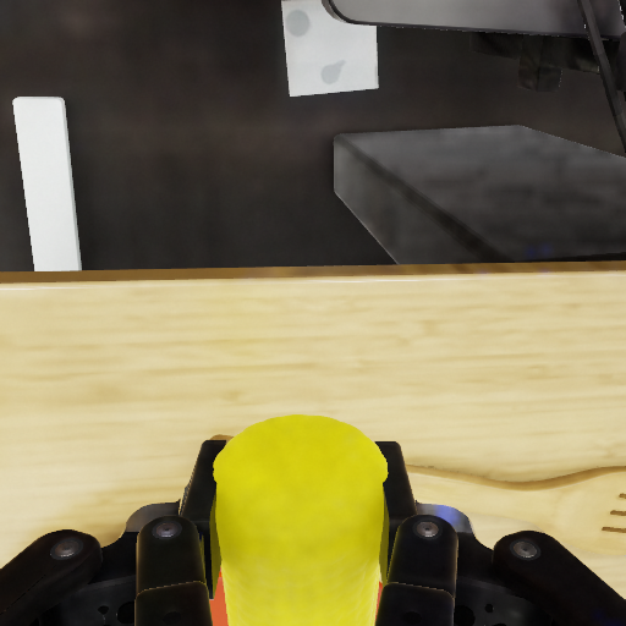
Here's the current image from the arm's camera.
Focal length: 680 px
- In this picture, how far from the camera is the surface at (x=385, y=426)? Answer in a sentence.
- Relative to the camera, the surface at (x=385, y=426) sits at a depth of 34.4 cm.
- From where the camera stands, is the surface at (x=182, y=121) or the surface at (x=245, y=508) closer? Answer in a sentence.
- Weighing the surface at (x=182, y=121) against the surface at (x=245, y=508) for camera distance, the nearer is the surface at (x=245, y=508).
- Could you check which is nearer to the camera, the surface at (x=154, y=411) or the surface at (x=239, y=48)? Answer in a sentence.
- Of the surface at (x=239, y=48) and the surface at (x=154, y=411), the one nearer the lens is the surface at (x=154, y=411).
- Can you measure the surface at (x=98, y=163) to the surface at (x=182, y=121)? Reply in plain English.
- Straight-line distance, the surface at (x=98, y=163) to the surface at (x=182, y=121): 14.8 cm.
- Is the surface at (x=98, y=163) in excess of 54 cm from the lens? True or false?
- true
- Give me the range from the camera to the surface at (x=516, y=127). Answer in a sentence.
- The surface at (x=516, y=127) has a depth from the camera of 111.9 cm.
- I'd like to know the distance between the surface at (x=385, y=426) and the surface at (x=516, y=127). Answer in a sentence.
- From the surface at (x=385, y=426) to the surface at (x=516, y=127) it is 90.7 cm.
